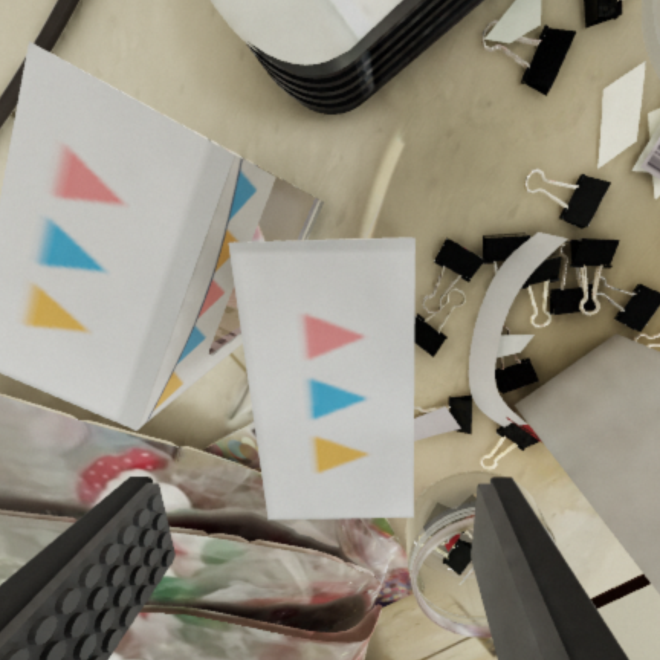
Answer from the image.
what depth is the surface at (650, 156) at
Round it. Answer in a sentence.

Relative to the camera, the surface at (650, 156) sits at a depth of 17 centimeters.

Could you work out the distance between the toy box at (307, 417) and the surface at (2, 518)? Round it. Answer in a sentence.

Going straight from the toy box at (307, 417) to the surface at (2, 518) covers 24 centimeters.

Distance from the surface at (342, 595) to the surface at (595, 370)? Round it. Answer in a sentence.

A straight line from the surface at (595, 370) to the surface at (342, 595) would be 23 centimeters long.

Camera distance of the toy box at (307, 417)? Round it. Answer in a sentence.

Relative to the camera, the toy box at (307, 417) sits at a depth of 10 centimeters.

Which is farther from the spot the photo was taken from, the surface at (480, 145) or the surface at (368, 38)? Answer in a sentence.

Between the surface at (480, 145) and the surface at (368, 38), the one lying at greater depth is the surface at (480, 145).

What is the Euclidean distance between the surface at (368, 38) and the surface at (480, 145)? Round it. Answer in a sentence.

The Euclidean distance from the surface at (368, 38) to the surface at (480, 145) measures 8 centimeters.

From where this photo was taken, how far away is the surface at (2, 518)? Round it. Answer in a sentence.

The surface at (2, 518) sits 23 centimeters from the camera.

